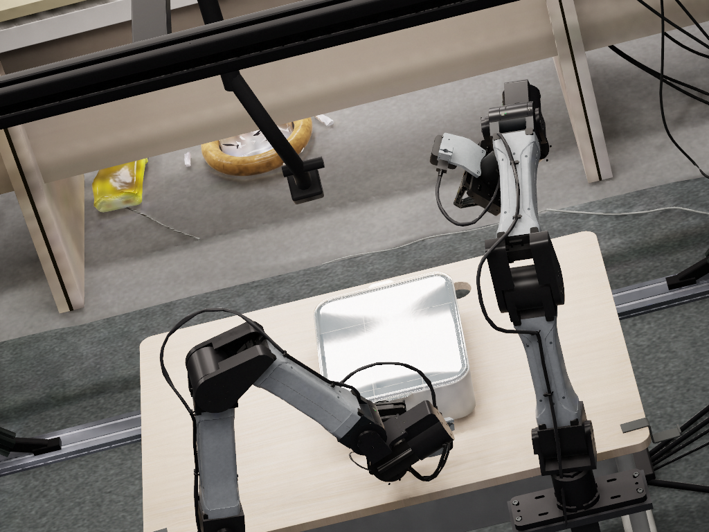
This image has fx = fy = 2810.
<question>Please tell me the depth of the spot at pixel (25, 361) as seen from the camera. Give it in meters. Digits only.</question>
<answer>5.9</answer>
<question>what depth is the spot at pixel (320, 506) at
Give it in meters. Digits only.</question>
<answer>4.3</answer>
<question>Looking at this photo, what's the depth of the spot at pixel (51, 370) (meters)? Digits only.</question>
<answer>5.9</answer>
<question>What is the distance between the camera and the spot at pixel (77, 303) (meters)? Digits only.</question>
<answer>6.0</answer>
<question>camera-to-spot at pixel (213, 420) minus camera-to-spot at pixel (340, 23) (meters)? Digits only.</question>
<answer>1.2</answer>
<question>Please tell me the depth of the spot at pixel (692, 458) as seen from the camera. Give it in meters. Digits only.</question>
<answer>5.2</answer>
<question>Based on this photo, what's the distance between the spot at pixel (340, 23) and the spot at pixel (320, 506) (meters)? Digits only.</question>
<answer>1.6</answer>
